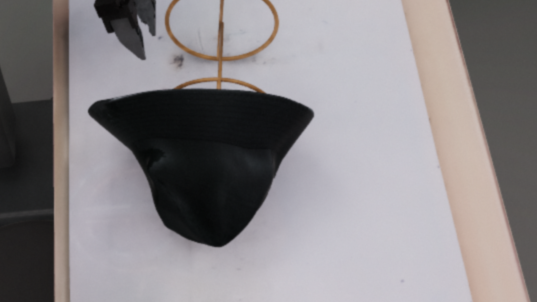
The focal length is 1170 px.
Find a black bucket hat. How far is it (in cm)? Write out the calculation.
Position in the image: (188, 172)
Edge pixels: (118, 97), (270, 187)
Size in pixels = sqrt((270 - 118)^2 + (187 - 97)^2) = 177 px
Physical size ≈ 22.3 cm
Depth = focal length * physical size / size in pixels = 1170 * 22.3 / 177 = 147.4 cm
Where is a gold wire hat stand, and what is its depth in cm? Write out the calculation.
Position in the image: (271, 39)
Edge pixels: (168, 34), (273, 38)
Size in pixels = sqrt((273 - 168)^2 + (38 - 34)^2) = 105 px
Physical size ≈ 15.3 cm
Depth = focal length * physical size / size in pixels = 1170 * 15.3 / 105 = 170.5 cm
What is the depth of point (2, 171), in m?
2.228
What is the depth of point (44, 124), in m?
2.282
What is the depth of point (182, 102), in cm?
140.7
